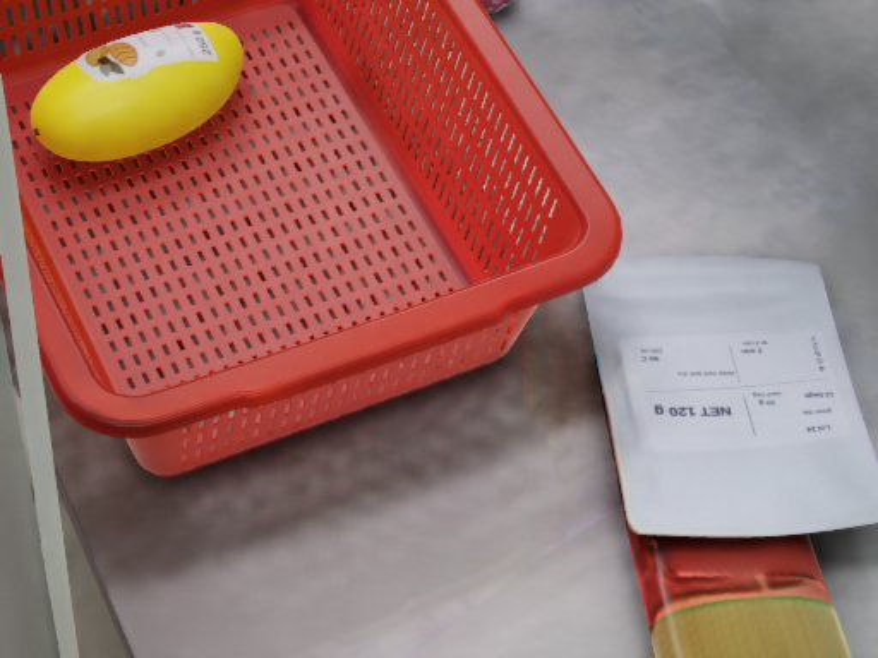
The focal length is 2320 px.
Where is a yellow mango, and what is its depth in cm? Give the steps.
Pixel: (112, 124)
Endpoints: (32, 130), (241, 64)
Span in the image = sqrt((241 - 32)^2 + (130 - 64)^2) = 219 px
True span ≈ 11.3 cm
Distance from the camera = focal length * true span / span in the image = 2320 * 11.3 / 219 = 119.7 cm
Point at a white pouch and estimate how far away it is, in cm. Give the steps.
Pixel: (769, 449)
Endpoints: (607, 418), (848, 371)
Span in the image = sqrt((848 - 607)^2 + (418 - 371)^2) = 246 px
True span ≈ 12.1 cm
Distance from the camera = focal length * true span / span in the image = 2320 * 12.1 / 246 = 114.1 cm
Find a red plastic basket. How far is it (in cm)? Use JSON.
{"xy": [74, 355], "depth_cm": 99.1}
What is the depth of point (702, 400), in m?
1.091
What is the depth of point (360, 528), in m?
1.069
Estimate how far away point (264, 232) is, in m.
1.170
